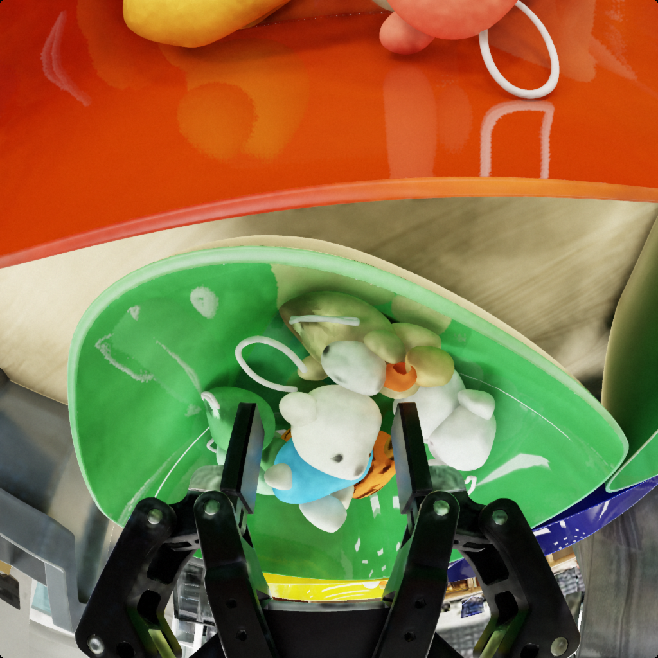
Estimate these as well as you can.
### Quick check: how far is pixel (115, 267) from the plush toy at (382, 351), in centimetres? A rough figure will do. Tell me briefly.
Around 12cm, point to point.

### In this picture, how far from the camera is the plush toy at (382, 351), in centimetres? A rough figure will do. Tell me briefly.
The camera is 11cm from the plush toy at (382, 351).

### Is pixel (222, 494) more remote from the camera than the toys at (484, 49)?
yes

### Checking: how far is pixel (214, 411) from my camera right now, in centimetres? A rough figure will do. Tell me briefly.
That's 14cm.

### Identify whichever of pixel (317, 439) and pixel (538, 329) lies farther from the camera. Tell me briefly.
That would be pixel (538, 329).

